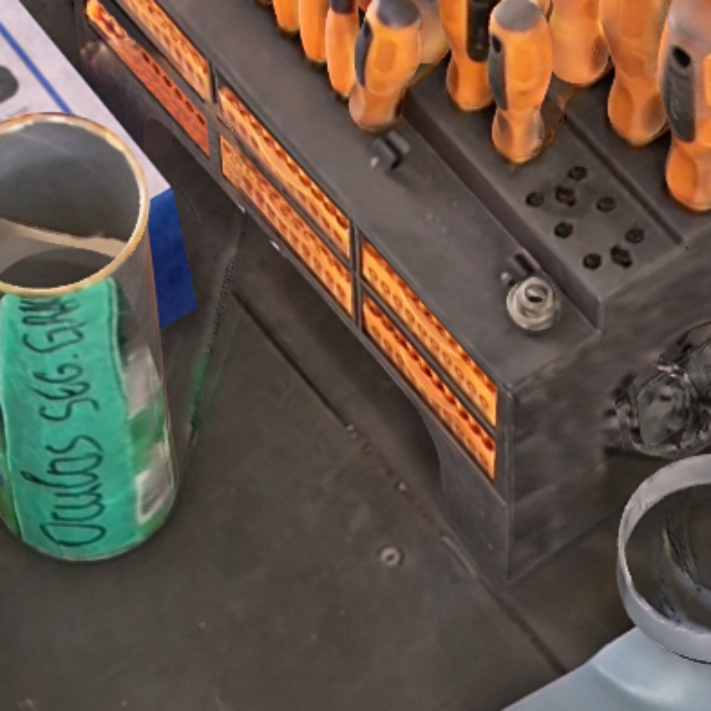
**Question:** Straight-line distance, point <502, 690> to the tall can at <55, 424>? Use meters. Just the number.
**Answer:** 0.18

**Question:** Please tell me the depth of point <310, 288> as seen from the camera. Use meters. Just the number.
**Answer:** 1.68

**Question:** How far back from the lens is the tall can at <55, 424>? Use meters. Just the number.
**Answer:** 1.54

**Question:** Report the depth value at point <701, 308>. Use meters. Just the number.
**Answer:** 1.55

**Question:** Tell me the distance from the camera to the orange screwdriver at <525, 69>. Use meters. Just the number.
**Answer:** 1.47

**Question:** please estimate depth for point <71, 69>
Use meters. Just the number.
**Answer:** 1.67

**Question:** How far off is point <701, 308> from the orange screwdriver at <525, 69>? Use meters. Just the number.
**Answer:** 0.13

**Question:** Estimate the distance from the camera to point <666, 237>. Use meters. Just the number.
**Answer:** 1.50

